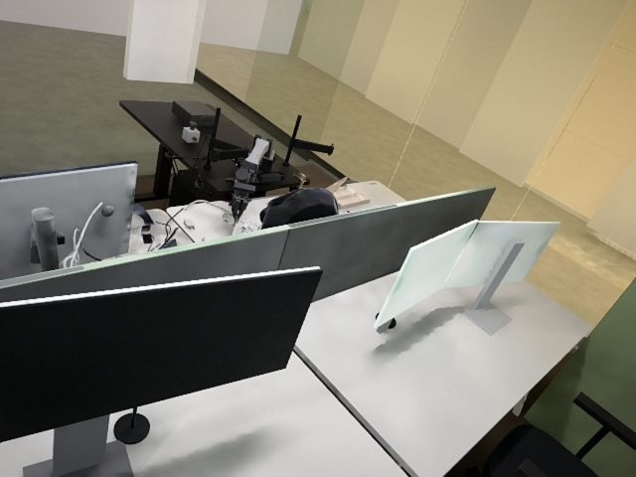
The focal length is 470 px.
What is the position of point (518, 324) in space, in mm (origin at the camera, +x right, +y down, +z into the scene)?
(959, 412, 2258)

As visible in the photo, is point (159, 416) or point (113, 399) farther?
point (159, 416)

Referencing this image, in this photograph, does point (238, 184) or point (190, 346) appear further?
point (238, 184)

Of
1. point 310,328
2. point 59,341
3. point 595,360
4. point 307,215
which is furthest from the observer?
point 595,360

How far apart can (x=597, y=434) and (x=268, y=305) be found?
1.667m

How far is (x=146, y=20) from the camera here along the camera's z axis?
3.143 meters

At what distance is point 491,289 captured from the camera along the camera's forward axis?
2.188 m

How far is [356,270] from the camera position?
2042 mm

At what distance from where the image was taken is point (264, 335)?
114.8 cm

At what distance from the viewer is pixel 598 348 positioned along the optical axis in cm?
244.2

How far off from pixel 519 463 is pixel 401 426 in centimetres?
67.9

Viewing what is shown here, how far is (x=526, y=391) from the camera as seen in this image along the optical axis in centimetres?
186.0

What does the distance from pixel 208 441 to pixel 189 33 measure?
2.998 metres

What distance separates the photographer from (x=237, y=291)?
1.005 m

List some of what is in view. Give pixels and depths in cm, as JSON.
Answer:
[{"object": "black backpack", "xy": [300, 199], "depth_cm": 164.9}]

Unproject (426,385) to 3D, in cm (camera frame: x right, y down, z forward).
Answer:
(39.7, 53.5, 172.0)

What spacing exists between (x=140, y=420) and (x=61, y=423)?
1.046 feet

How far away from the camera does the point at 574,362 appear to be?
2.537 metres
